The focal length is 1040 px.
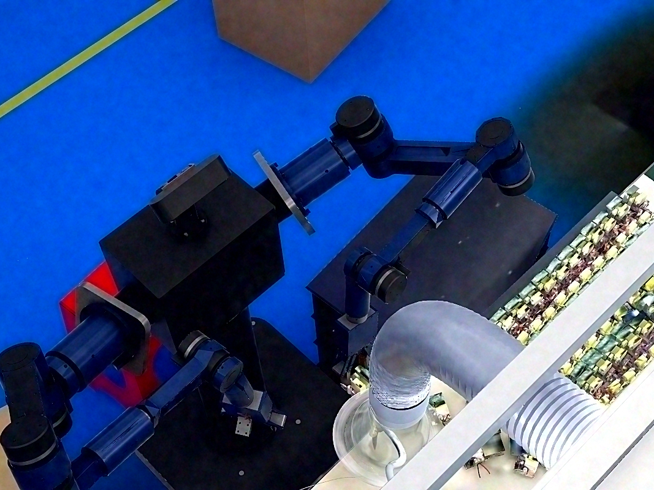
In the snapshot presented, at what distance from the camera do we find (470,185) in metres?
1.929

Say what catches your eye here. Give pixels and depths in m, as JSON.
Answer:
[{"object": "grey flexible duct", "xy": [406, 343], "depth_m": 1.493}]

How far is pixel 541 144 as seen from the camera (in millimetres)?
3632

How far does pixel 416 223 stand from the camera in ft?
6.271

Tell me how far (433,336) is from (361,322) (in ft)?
1.934

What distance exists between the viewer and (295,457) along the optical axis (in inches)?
103.13

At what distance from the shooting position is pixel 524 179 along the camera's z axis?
2.021 metres

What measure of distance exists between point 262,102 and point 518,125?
0.924 metres

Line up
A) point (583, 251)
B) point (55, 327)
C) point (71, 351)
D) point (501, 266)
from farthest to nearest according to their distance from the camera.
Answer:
point (55, 327), point (501, 266), point (583, 251), point (71, 351)

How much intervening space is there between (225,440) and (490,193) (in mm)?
956

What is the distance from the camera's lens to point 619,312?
2.355m

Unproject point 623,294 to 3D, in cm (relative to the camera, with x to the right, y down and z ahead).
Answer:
(36.6, 6.2, 128.4)

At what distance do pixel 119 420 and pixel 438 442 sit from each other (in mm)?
667

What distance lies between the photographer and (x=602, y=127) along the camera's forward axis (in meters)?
3.665

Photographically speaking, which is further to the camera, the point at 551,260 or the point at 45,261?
the point at 45,261

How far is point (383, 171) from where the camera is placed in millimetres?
2150

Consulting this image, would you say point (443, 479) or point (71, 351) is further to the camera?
point (71, 351)

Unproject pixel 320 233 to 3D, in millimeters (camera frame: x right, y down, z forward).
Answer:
(-22, -38, 3461)
